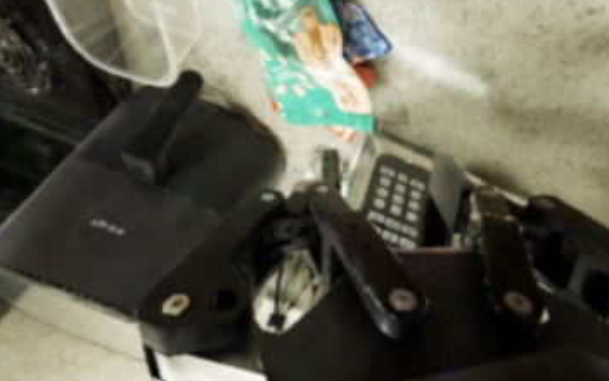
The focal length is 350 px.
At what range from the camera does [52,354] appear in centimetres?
59.3

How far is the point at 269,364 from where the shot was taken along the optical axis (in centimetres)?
7.4

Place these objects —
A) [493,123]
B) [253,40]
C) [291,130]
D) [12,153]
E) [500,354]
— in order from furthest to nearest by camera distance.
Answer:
1. [12,153]
2. [291,130]
3. [493,123]
4. [253,40]
5. [500,354]

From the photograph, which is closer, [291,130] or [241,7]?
[241,7]

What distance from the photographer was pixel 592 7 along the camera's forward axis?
248 millimetres

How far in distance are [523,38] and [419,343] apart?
0.331 metres

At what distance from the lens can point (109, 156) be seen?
0.446 meters

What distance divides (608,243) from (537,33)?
0.901 ft

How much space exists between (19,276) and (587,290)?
0.446m

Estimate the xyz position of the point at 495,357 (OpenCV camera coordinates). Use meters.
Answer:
(0.039, 0.033, 0.069)

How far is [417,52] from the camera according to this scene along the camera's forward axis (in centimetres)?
33.8

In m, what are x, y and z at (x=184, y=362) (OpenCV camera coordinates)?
(-0.024, 0.036, 0.082)

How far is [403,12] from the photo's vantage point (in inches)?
12.22

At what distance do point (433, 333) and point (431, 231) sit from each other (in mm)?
306

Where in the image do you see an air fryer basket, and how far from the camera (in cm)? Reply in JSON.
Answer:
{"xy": [189, 132], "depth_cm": 47.7}

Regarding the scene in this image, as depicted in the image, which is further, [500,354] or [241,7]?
[241,7]

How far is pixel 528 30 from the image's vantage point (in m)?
0.280

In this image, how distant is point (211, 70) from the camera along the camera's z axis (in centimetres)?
46.6
